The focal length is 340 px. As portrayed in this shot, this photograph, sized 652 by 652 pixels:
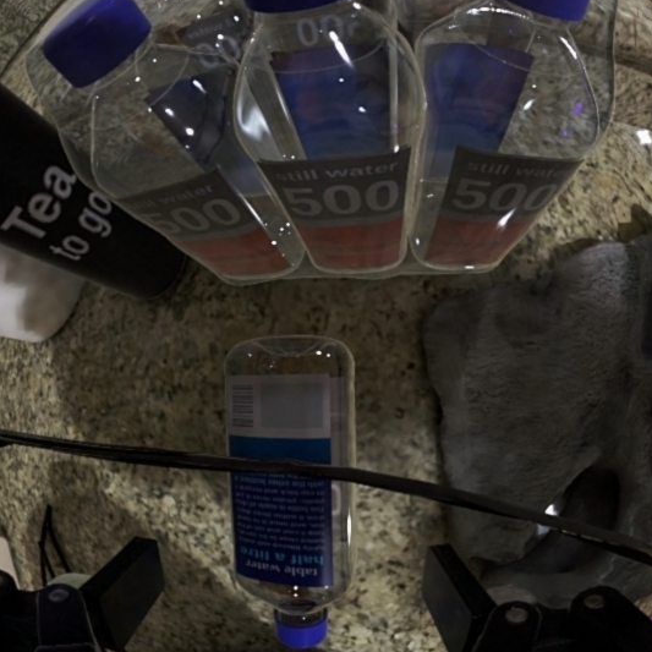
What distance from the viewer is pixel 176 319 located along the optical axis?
22.3 cm

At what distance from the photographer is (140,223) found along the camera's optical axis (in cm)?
17.2

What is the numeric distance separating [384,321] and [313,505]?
11.3 centimetres

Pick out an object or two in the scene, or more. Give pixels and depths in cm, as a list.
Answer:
- grey towel (650, 382): 13.0 cm

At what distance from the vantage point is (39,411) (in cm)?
23.4

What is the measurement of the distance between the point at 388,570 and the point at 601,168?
0.336 metres

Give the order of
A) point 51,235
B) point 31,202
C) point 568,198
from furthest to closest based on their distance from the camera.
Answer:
point 568,198 → point 51,235 → point 31,202

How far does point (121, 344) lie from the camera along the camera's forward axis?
22.8cm

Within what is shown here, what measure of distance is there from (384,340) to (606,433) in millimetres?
150

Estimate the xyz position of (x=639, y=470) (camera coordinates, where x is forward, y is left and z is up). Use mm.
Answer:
(113, -167, -77)

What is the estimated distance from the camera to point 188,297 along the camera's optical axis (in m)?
0.224

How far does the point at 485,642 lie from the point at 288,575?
0.111m

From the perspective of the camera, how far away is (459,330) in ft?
0.603

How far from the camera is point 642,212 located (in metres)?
0.179

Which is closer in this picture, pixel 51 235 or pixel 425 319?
pixel 51 235

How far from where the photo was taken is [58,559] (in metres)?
0.207

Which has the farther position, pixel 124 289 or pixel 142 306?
pixel 142 306

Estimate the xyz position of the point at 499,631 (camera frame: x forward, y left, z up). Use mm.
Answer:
(41, -35, -60)
